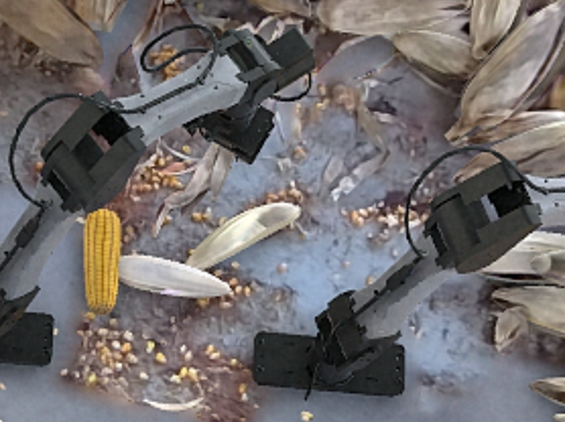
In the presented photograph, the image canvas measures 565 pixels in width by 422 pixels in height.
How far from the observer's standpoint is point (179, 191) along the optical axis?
4.37m

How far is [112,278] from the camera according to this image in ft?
14.47

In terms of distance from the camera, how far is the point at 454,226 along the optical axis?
4126 millimetres

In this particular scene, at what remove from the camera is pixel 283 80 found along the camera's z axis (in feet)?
13.98

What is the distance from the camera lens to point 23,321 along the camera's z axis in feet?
14.40

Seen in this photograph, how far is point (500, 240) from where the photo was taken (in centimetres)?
409.6

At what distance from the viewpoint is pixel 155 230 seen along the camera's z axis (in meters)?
4.36

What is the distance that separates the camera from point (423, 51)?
182.29 inches

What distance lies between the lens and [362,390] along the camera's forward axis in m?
4.43
